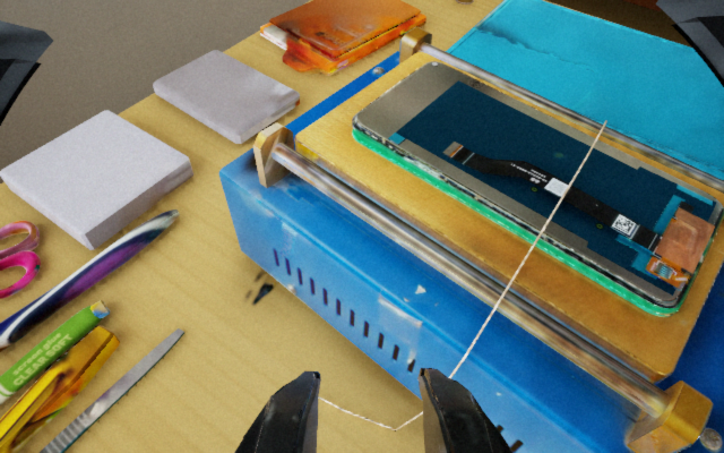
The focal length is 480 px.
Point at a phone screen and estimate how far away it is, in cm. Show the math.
Location: (476, 128)
Endpoints: (392, 87), (566, 188)
Span in pixels = √((566 − 392)² + (188 − 87)²) = 201 px
Physical span ≈ 10.4 cm
Depth = focal length × physical span ÷ span in pixels = 480 × 10.4 ÷ 201 = 24.8 cm
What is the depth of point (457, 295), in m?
0.218
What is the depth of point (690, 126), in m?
0.435
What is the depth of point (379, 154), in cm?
23.7
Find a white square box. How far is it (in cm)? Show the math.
Location: (123, 167)
Endpoints: (42, 213), (149, 134)
Span in pixels = √((149 − 42)² + (213 − 134)²) = 133 px
Physical span ≈ 9.3 cm
Depth = focal length × physical span ÷ span in pixels = 480 × 9.3 ÷ 133 = 33.6 cm
